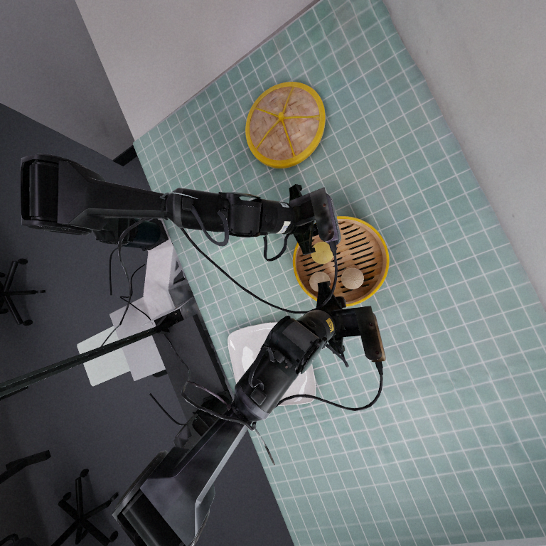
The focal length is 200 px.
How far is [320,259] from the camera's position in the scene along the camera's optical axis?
18.96 inches

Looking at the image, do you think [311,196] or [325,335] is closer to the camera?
[325,335]

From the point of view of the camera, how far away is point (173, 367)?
65.3cm

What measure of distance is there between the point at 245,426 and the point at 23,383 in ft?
1.31

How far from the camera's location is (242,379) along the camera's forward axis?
26.0 centimetres

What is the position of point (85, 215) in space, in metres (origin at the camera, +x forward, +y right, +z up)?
(0.262, -0.247, 0.076)

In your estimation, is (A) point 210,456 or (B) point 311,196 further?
(B) point 311,196

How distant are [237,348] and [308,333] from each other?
0.40 metres

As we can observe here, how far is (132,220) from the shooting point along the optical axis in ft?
1.82

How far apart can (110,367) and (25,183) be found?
913mm

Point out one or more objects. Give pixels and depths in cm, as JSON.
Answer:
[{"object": "bamboo steamer lid", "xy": [281, 131], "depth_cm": 52.2}]

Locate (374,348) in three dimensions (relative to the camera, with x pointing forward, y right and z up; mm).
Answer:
(320, 163, -122)

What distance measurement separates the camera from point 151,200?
0.894 feet

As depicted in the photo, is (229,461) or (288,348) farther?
(229,461)

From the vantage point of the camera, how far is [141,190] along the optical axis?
10.76 inches

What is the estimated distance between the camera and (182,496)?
0.723ft

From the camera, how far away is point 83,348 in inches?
36.48

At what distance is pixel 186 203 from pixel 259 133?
0.41m
